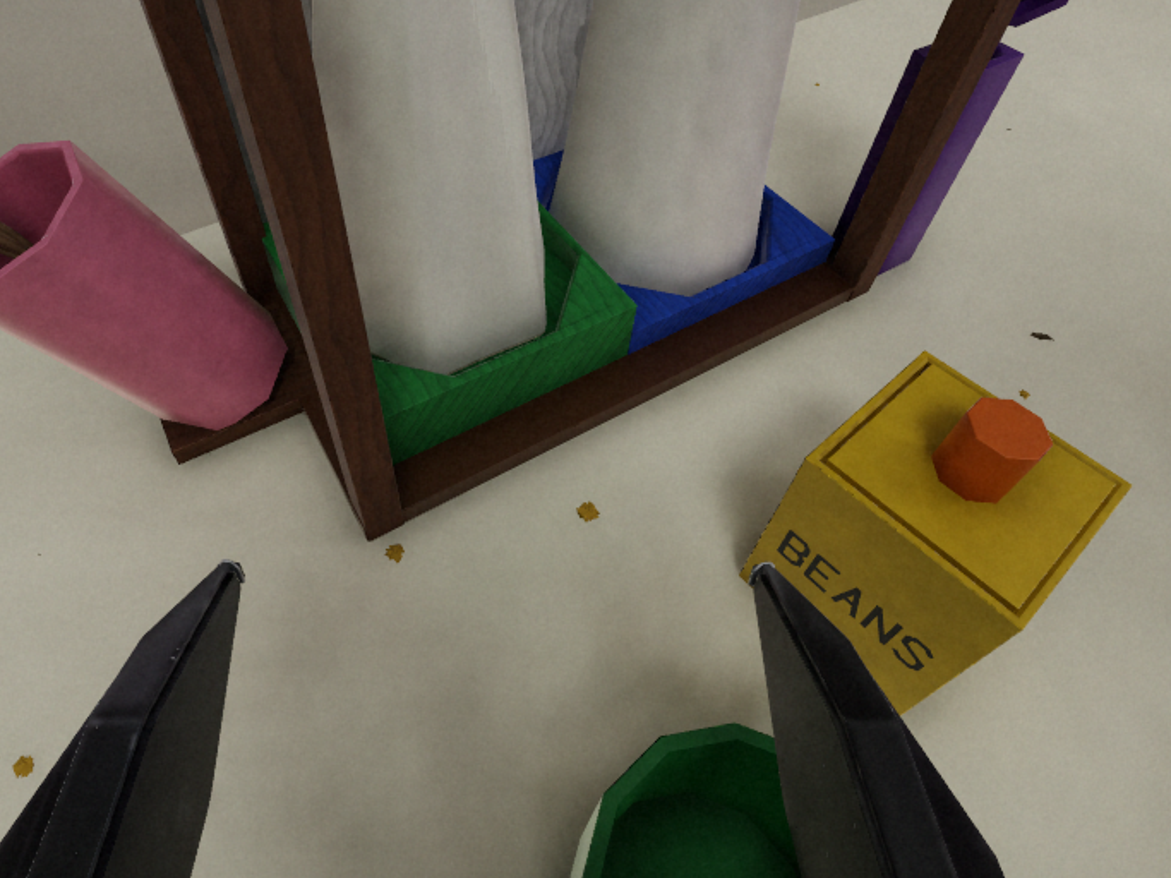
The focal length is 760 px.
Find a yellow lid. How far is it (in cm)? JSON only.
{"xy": [1024, 484], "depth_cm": 17.4}
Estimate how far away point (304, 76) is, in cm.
12.1
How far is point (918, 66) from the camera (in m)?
0.251
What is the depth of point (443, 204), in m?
0.207
